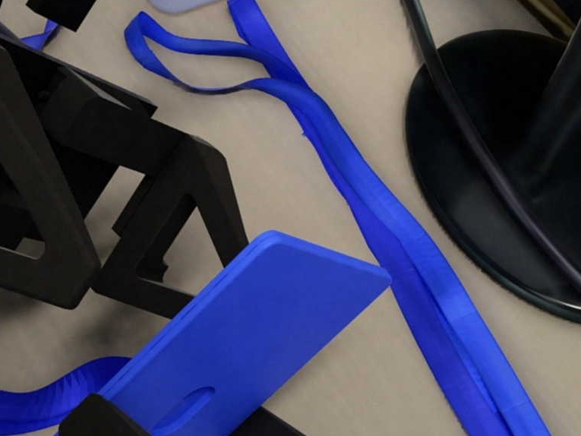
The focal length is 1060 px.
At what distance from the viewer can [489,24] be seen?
24.01 inches

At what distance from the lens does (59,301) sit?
277 millimetres

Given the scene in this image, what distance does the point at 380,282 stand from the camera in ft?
1.024

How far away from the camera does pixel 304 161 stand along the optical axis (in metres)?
0.546

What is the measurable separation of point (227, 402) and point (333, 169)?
24.1 cm

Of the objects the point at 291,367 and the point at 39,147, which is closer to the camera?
the point at 39,147

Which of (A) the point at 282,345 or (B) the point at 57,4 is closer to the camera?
(A) the point at 282,345

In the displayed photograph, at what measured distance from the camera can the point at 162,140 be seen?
38.1 cm

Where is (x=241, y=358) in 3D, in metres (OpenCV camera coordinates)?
(-0.014, 0.040, 0.301)

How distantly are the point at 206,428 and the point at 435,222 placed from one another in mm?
234

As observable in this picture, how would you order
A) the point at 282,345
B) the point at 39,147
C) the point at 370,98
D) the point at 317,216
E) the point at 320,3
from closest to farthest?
the point at 39,147 < the point at 282,345 < the point at 317,216 < the point at 370,98 < the point at 320,3

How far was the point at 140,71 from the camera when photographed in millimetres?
576

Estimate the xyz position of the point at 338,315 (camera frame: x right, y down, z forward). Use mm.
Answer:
(14, 29, 314)

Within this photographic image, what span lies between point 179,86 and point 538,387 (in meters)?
0.245

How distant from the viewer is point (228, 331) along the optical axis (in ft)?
0.932

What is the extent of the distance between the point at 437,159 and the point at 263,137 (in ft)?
0.299

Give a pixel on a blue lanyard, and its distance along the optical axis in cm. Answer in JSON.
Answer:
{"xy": [482, 346], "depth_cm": 48.0}

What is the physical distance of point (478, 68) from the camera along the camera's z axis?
0.563 metres
